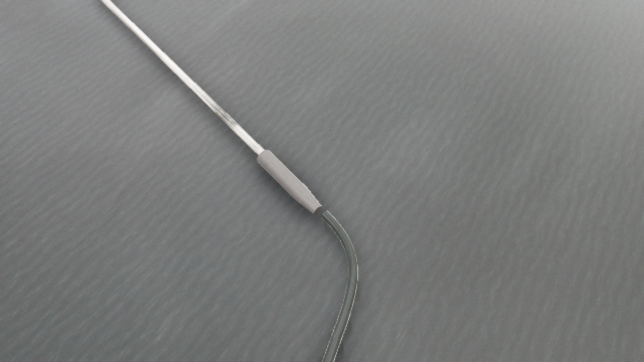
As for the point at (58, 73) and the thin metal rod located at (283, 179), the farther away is the point at (58, 73).
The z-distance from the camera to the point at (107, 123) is 22 centimeters.
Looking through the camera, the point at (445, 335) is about 17 centimeters away.
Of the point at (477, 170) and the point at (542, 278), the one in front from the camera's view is the point at (542, 278).
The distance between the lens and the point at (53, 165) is 20 centimeters.
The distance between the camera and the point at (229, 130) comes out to 22 centimeters.
